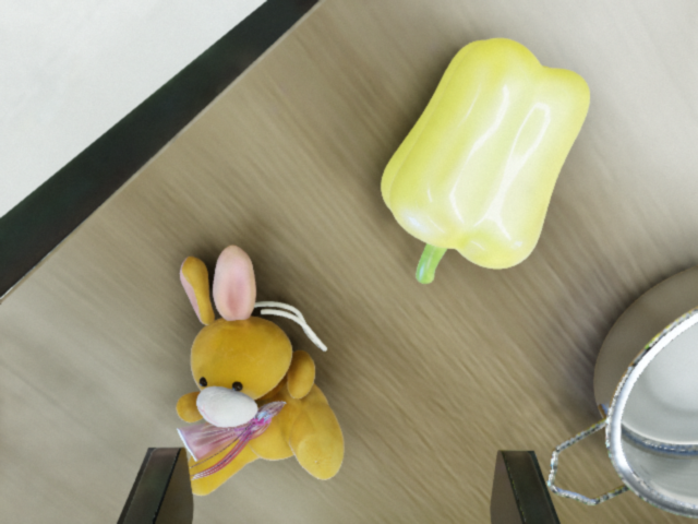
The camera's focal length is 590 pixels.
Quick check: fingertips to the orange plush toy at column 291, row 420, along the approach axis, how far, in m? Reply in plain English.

To be level with the orange plush toy at column 291, row 420, the gripper must still advance 0.055 metres.

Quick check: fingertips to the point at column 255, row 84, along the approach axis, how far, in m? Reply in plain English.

To be level with the point at column 255, row 84, the gripper must still advance 0.085 metres.

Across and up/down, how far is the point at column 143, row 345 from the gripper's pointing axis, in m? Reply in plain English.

The sideways and vertical offset from the gripper's axis to the point at column 143, row 345 is 0.075 metres left and 0.026 metres down.

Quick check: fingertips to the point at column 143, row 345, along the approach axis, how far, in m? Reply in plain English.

To be level with the point at column 143, row 345, the gripper must still advance 0.083 metres.

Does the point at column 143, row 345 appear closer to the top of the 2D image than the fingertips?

Yes.

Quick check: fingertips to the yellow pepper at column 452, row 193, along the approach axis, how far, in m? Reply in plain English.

To be level with the yellow pepper at column 452, row 193, the gripper must still advance 0.041 metres.

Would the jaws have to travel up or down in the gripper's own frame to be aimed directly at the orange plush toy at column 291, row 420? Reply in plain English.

In gripper coordinates, the vertical direction toward the orange plush toy at column 291, row 420 is down.

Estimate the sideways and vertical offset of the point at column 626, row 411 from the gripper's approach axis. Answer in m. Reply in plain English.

To center the point at column 626, row 411 on the tool axis, the gripper moves 0.112 metres right and 0.056 metres down.

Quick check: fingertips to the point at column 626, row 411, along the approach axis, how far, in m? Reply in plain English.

To be level with the point at column 626, row 411, the gripper must still advance 0.082 metres.

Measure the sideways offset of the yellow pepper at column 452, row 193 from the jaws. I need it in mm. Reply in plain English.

The left/right displacement of the yellow pepper at column 452, row 193 relative to the tool tip is 28 millimetres right.

